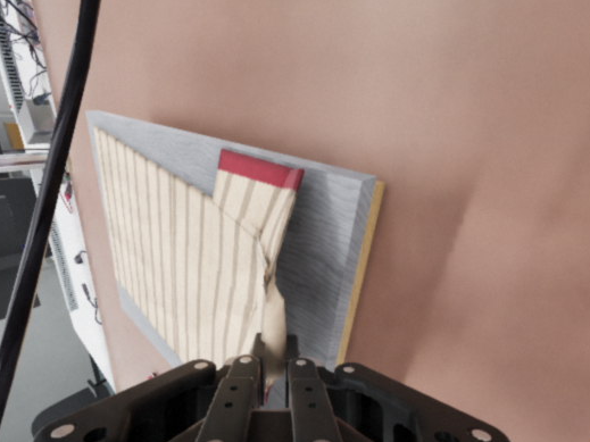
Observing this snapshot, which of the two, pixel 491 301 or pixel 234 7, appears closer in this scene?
pixel 491 301

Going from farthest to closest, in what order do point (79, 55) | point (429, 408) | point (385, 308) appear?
point (385, 308)
point (429, 408)
point (79, 55)

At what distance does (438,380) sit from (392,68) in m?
0.27

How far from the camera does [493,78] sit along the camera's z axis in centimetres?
19.5

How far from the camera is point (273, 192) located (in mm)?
202

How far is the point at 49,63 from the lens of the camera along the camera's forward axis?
2.447 feet

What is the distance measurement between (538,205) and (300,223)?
15.4 centimetres

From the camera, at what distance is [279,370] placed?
0.15 metres

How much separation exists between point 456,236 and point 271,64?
0.24 metres

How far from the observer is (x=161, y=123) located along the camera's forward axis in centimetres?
46.2

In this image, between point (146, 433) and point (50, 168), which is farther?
point (146, 433)

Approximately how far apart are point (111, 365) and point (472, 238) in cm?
150.7

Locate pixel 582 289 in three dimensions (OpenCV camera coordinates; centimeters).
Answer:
(18.0, 4.4, 19.3)

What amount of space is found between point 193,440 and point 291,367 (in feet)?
0.16

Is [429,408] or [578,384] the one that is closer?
[429,408]

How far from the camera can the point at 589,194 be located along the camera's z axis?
0.18 m

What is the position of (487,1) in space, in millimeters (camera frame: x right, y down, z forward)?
(117, -135, 189)

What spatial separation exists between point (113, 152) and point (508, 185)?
435mm

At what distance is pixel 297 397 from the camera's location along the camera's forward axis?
89 millimetres

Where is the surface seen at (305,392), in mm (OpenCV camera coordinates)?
(3, 55, 91)

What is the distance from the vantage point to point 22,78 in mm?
1002

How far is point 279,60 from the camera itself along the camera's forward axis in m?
0.29

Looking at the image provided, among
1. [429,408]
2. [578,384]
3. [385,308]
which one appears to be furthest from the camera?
[385,308]
